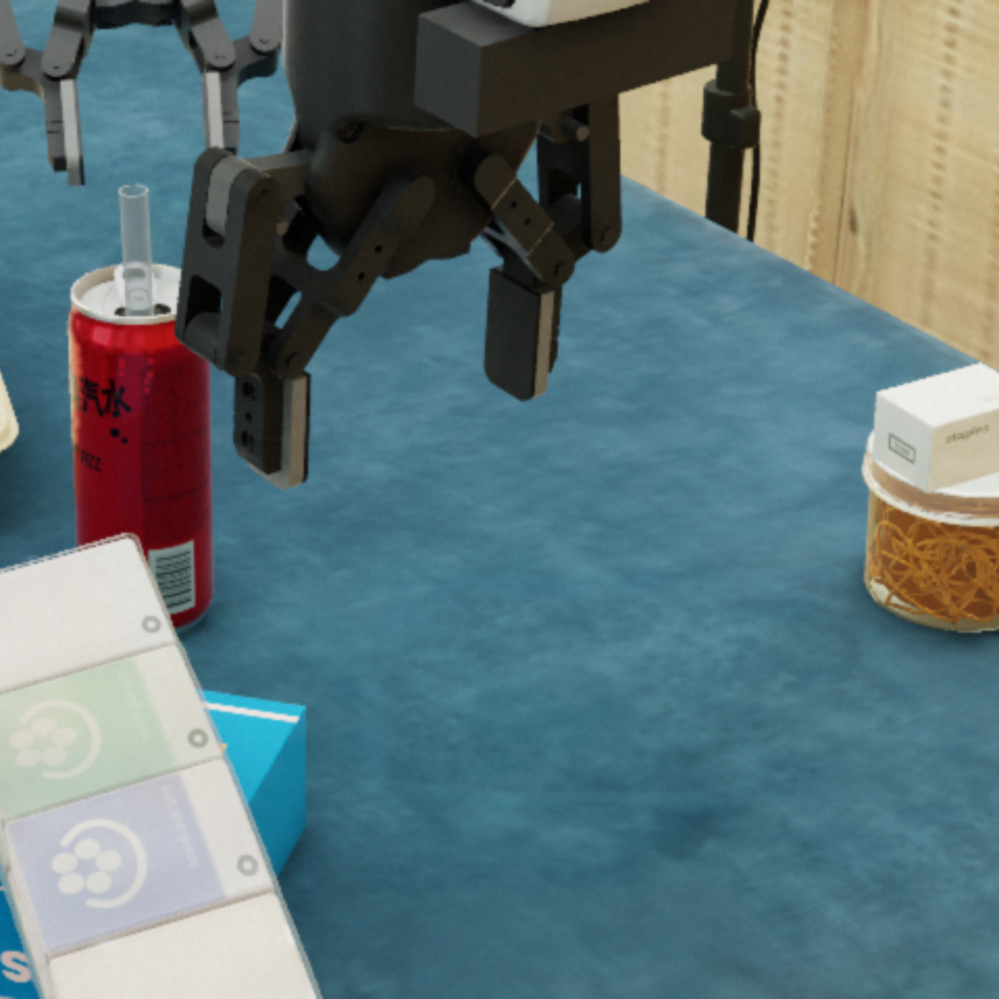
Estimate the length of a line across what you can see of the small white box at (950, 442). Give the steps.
Real size ≈ 4.7 cm
Opposite edges: (932, 377), (962, 482)
Size in pixels = √((962 − 932)² + (482 − 377)²) = 109 px
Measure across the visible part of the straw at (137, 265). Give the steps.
Real size ≈ 5.2 cm
Opposite edges: (133, 185), (140, 316)
Size in pixels = √((140 − 133)² + (316 − 185)²) = 131 px
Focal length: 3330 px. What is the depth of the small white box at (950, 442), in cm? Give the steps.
Depth = focal length × real size / size in pixels = 3330 × 4.7 / 109 = 143.6 cm
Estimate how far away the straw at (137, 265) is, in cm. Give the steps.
Depth = focal length × real size / size in pixels = 3330 × 5.2 / 131 = 132.2 cm
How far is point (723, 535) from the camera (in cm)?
146.1
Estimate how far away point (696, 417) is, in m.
1.565
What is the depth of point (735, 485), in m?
1.504
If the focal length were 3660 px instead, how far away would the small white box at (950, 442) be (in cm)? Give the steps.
Depth = focal length × real size / size in pixels = 3660 × 4.7 / 109 = 157.8 cm
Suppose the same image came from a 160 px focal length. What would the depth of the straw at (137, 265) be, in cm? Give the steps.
Depth = focal length × real size / size in pixels = 160 × 5.2 / 131 = 6.4 cm
